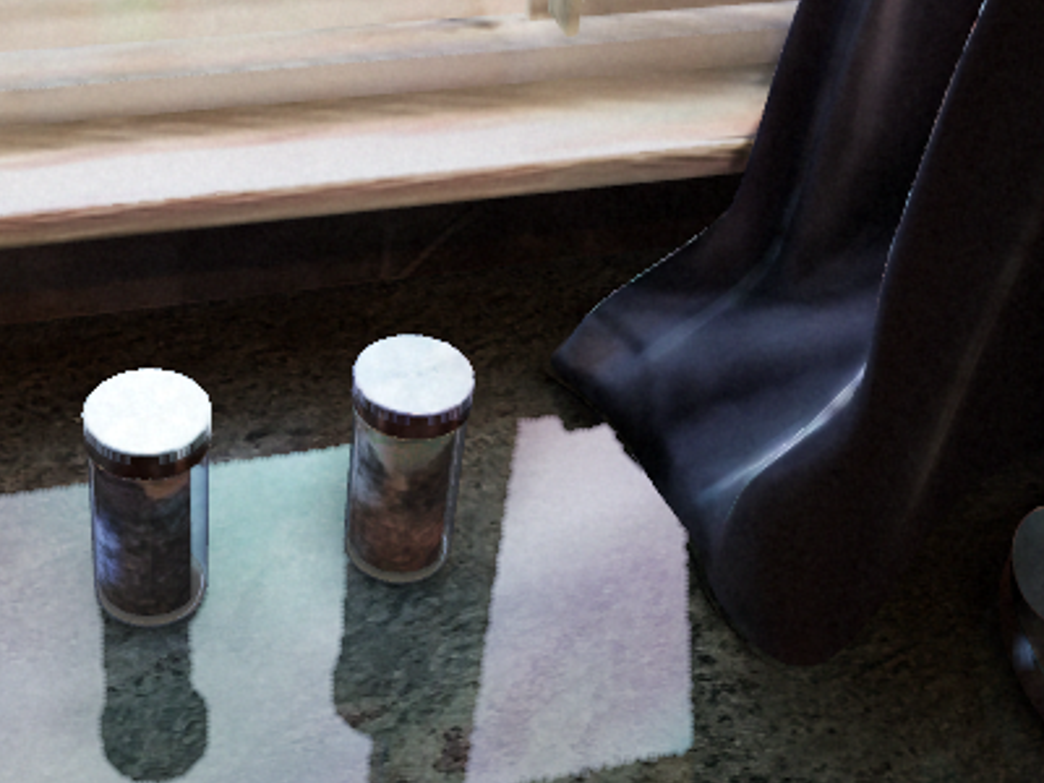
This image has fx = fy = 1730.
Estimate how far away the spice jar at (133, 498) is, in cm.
61.1
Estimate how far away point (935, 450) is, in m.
0.686
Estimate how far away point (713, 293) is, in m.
0.784
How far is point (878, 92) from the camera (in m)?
0.763
